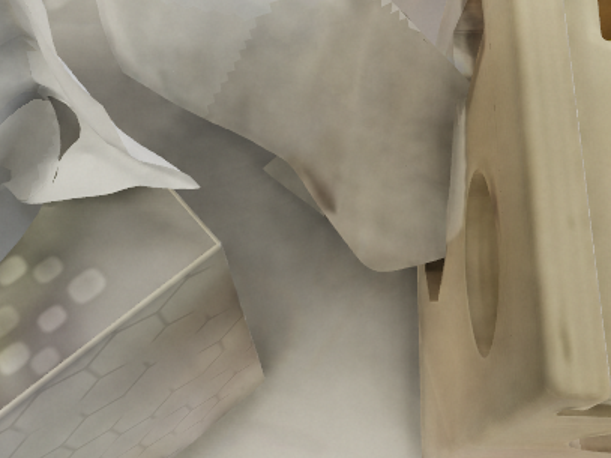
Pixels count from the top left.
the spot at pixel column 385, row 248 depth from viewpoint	23.4 cm
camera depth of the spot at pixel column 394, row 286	27.6 cm
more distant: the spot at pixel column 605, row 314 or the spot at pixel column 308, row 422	the spot at pixel column 308, row 422
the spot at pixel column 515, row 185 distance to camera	14.2 cm
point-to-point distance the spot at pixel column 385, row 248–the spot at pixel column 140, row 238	10.9 cm
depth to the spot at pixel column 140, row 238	14.2 cm
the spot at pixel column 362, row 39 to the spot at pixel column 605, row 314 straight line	10.0 cm
